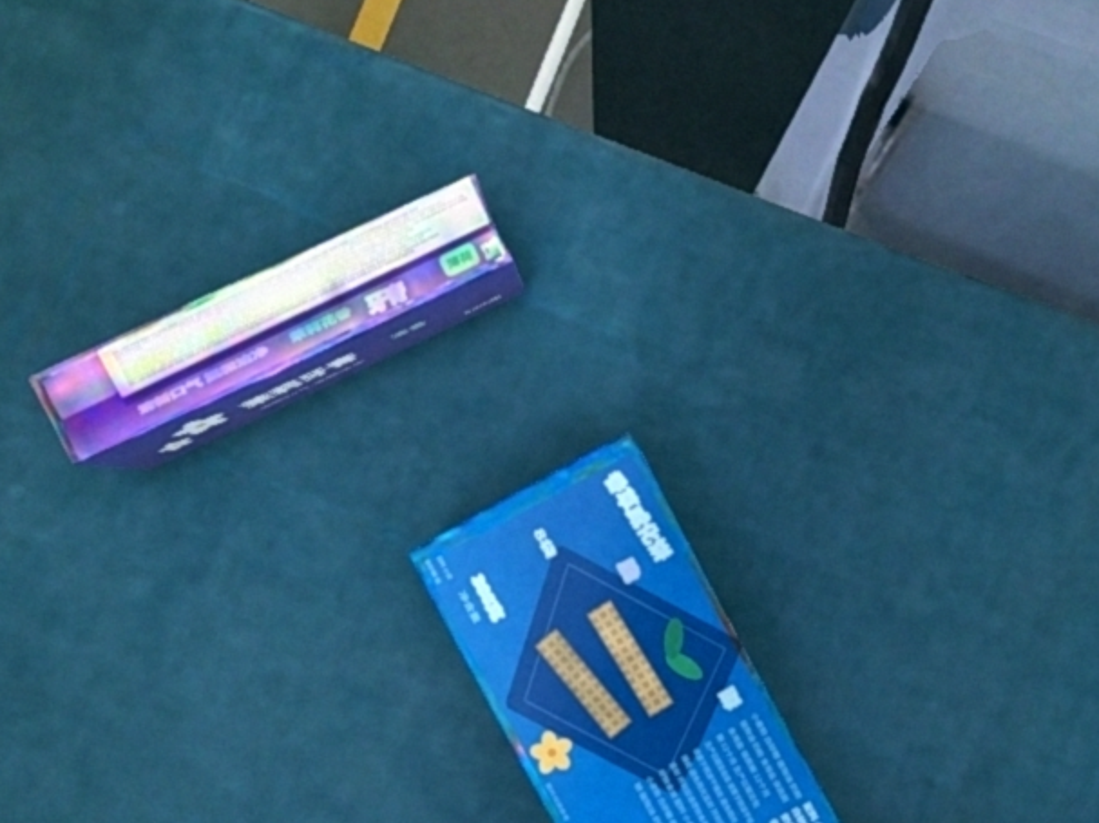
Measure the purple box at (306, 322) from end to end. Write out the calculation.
True size ≈ 18.6 cm
Edges: (59, 437), (497, 235)
Size in pixels = sqrt((497 - 59)^2 + (437 - 235)^2) = 482 px
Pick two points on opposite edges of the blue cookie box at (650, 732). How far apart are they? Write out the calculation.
True size ≈ 9.7 cm
Edges: (538, 793), (758, 675)
Size in pixels = sqrt((758 - 538)^2 + (793 - 675)^2) = 250 px
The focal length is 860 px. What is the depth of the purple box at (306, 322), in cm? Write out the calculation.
Depth = focal length * true size / size in pixels = 860 * 18.6 / 482 = 33.2 cm
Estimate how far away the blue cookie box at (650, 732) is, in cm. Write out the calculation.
Depth = focal length * true size / size in pixels = 860 * 9.7 / 250 = 33.4 cm
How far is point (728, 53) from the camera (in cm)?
50.9
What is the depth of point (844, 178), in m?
0.544
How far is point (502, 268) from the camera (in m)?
0.334
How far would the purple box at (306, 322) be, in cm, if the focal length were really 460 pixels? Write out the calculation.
Depth = focal length * true size / size in pixels = 460 * 18.6 / 482 = 17.8 cm
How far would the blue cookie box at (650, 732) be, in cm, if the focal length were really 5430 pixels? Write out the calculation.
Depth = focal length * true size / size in pixels = 5430 * 9.7 / 250 = 210.7 cm
